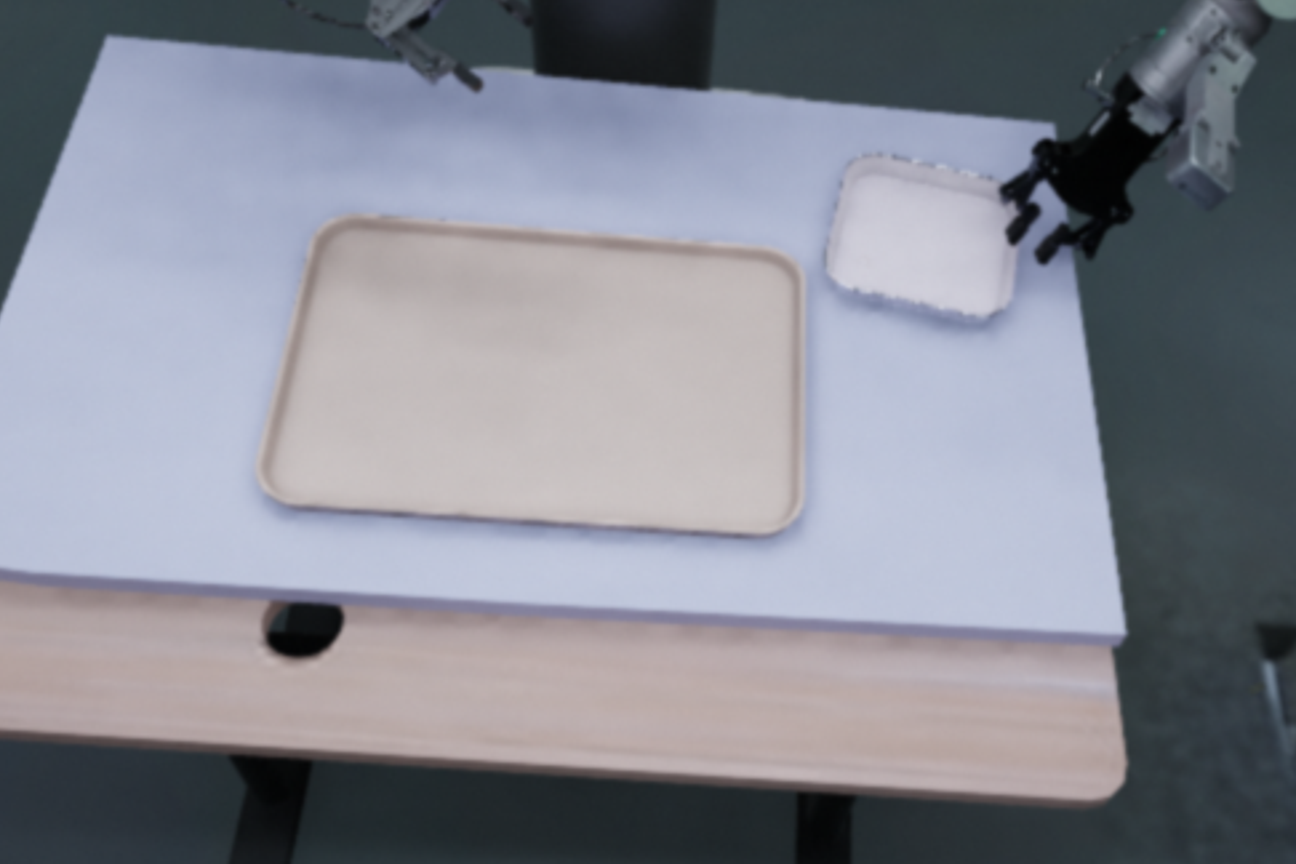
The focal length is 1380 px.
Prompt: What is the maximum extent of the beige rectangular tray?
1: 0.262 m
2: 0.378 m
3: 0.545 m
Response: 2

Prompt: What's the distance from my viewpoint to the white dish?
1: 1.098 m
2: 0.515 m
Response: 1

Prompt: Quick one: depth of the beige rectangular tray?
1: 4.183 m
2: 2.620 m
3: 1.027 m
4: 1.641 m
Response: 3

Prompt: Not the pixel distance, the real one: how far is the beige rectangular tray at pixel (609, 342) from the white dish at pixel (894, 260)?
1: 0.517 m
2: 0.241 m
Response: 2

